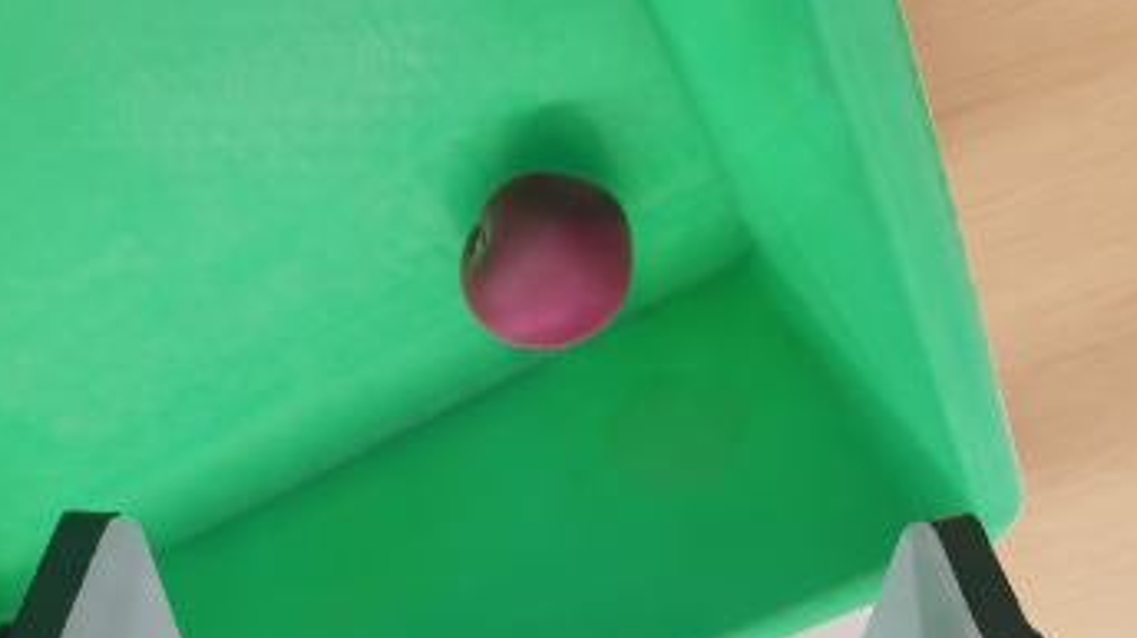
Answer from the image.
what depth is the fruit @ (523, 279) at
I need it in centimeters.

About 28.5 cm.

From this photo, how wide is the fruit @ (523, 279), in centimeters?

About 5.3 cm.

